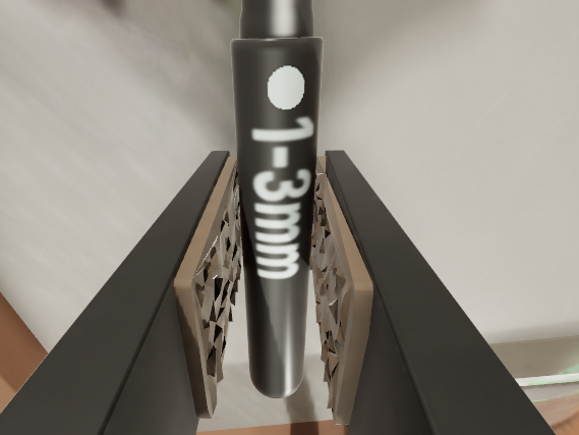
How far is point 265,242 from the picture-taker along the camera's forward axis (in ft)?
0.226

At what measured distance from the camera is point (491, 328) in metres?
0.135

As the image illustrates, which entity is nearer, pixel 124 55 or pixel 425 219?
pixel 124 55

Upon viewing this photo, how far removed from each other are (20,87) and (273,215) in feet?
0.264

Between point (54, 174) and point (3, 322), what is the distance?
6.6cm

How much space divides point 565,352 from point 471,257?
0.064m

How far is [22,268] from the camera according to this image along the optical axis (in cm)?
11.4

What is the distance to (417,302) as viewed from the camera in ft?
0.107

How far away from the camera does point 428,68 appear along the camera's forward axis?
0.299 ft

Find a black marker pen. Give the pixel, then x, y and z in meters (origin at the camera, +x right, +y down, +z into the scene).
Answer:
[268,137], at (-0.004, -0.014, 0.059)

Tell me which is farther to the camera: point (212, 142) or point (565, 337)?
point (565, 337)

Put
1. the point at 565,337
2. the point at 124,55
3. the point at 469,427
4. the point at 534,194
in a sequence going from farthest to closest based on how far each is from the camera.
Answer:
the point at 565,337
the point at 534,194
the point at 124,55
the point at 469,427

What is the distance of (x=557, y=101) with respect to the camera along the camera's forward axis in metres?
0.097

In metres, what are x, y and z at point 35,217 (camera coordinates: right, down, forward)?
(-0.084, 0.000, 0.105)

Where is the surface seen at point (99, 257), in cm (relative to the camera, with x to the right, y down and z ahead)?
(-6.7, 1.4, 11.3)

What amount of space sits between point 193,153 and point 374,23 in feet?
0.187

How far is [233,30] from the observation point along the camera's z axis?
0.277ft

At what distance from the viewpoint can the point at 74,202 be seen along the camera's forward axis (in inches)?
4.05
